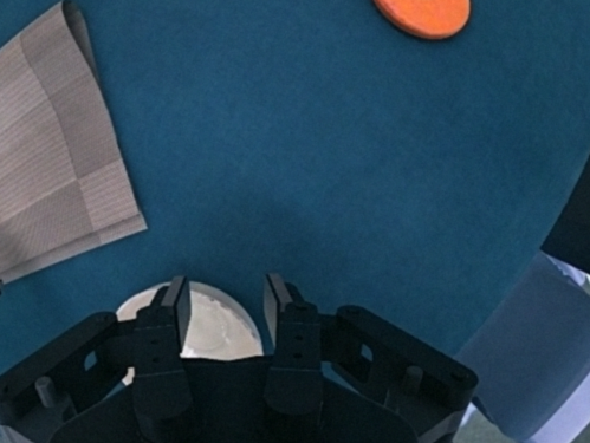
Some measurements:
- How much distance separates the camera from the orange disc at (434, 10)?
- ~20.3 cm
- The checked placemat at (52, 157) — depth?
- ~22.5 cm
- From where this photo was taken, how far away is the point at (8, 252)?
- ~23.8 cm
